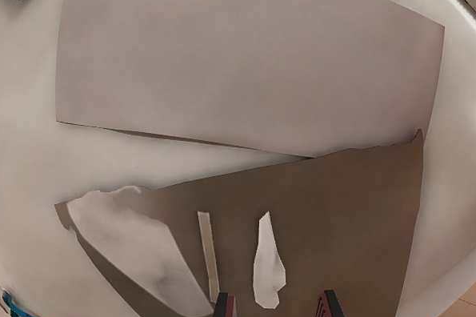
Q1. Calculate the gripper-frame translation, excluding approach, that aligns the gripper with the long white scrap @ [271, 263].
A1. left by 0.1 centimeters, up by 0.4 centimeters

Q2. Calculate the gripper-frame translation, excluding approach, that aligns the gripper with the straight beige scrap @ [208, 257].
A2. left by 3.8 centimeters, up by 0.8 centimeters

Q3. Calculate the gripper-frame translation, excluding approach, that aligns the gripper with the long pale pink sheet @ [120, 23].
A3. left by 7.9 centimeters, up by 13.9 centimeters

